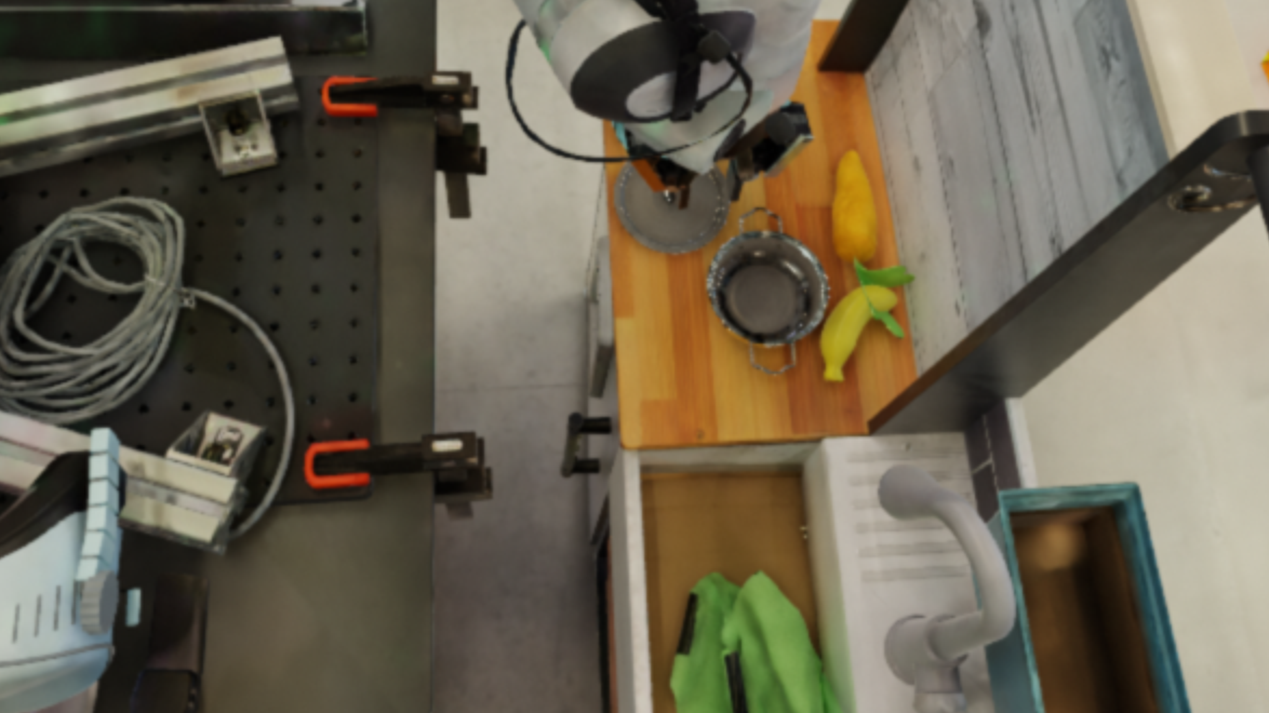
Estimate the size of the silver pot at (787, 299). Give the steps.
Physical span ≈ 9.9 cm
Edge pixels: (713, 260), (819, 322)
Span in pixels = √((819 − 713)² + (322 − 260)²) = 123 px
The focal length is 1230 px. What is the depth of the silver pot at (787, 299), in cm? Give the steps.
Distance = focal length × physical span / span in pixels = 1230 × 9.9 / 123 = 99.0 cm
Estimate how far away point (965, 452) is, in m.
0.991
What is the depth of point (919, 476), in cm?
81.2
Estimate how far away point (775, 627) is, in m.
0.947
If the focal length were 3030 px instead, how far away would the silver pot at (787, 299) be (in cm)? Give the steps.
Distance = focal length × physical span / span in pixels = 3030 × 9.9 / 123 = 243.9 cm
